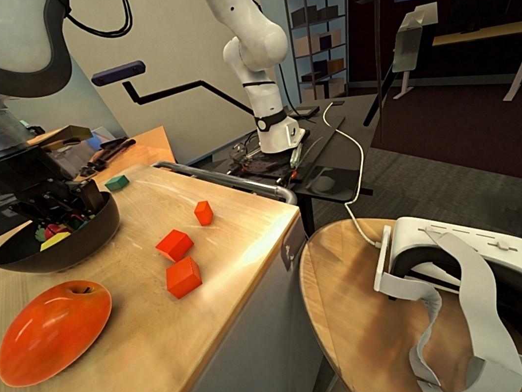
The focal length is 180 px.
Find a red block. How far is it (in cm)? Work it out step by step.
Position in the image: (189, 270)
Endpoints: (174, 264), (191, 290)
Size in the image = sqrt((191 - 174)^2 + (290 - 264)^2) = 31 px
True size ≈ 4.2 cm
Depth = focal length * true size / size in the image = 180 * 4.2 / 31 = 24.4 cm
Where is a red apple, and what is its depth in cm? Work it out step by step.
Position in the image: (43, 345)
Endpoints: (25, 306), (77, 358)
Size in the image = sqrt((77 - 25)^2 + (358 - 306)^2) = 74 px
True size ≈ 7.5 cm
Depth = focal length * true size / size in the image = 180 * 7.5 / 74 = 18.2 cm
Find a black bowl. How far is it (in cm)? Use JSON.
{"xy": [26, 258], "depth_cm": 27.3}
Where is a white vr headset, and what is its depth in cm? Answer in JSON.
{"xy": [463, 253], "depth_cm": 20.2}
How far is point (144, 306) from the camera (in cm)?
24.1
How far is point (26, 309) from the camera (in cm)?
18.7
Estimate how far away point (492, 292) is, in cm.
17.2
